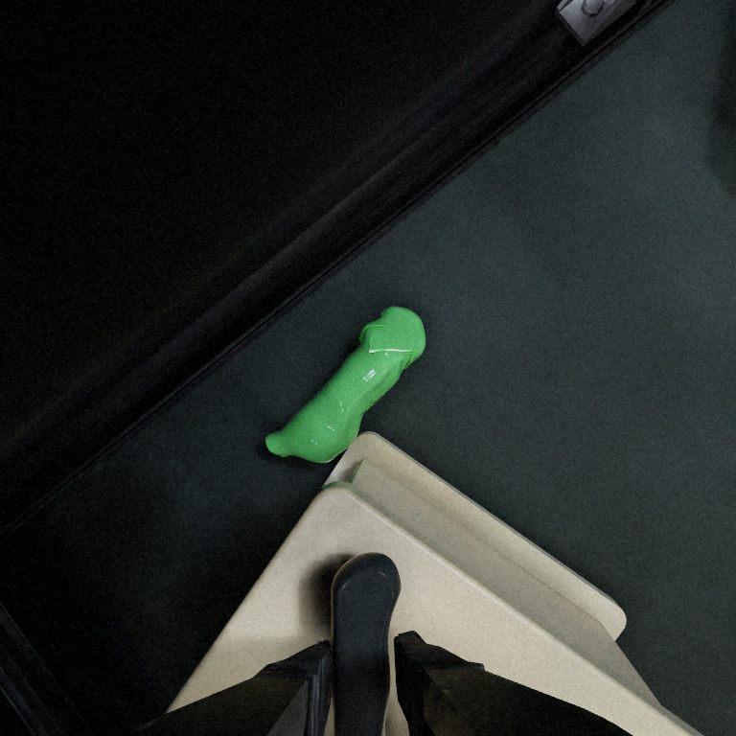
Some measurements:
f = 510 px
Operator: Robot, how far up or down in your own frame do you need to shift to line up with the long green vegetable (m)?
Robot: up 0.057
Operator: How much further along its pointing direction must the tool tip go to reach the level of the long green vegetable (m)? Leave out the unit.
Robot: 0.098
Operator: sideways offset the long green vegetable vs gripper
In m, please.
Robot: left 0.007
